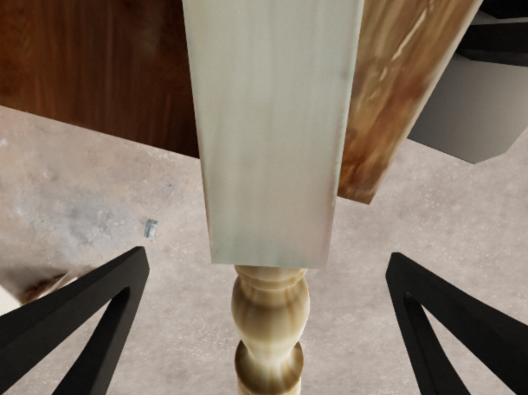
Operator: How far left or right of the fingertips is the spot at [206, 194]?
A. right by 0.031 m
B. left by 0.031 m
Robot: B.
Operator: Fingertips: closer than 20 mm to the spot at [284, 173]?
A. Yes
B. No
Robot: B.
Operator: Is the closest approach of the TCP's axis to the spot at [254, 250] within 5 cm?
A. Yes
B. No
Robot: A.
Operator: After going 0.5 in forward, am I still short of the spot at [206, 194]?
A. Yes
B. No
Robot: A.
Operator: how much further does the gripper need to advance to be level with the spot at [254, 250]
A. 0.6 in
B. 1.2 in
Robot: B.
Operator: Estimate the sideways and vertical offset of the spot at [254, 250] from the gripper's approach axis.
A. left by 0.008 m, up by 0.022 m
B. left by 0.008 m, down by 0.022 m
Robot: B.
